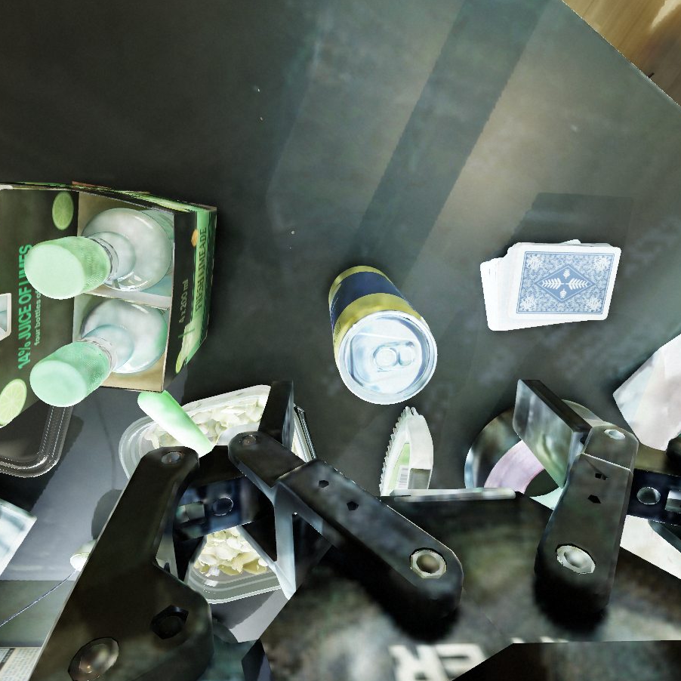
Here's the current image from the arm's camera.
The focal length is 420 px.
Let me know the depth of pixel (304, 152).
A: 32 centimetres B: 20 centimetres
A
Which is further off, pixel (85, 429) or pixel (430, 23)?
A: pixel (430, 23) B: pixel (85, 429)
B
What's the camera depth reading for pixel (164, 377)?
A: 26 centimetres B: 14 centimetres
A
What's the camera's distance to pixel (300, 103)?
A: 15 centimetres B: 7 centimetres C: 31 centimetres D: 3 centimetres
C
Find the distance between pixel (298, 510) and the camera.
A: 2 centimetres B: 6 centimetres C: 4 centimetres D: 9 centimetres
D
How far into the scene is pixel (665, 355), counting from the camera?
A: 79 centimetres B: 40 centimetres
B
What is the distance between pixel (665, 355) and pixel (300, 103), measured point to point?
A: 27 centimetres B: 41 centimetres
B
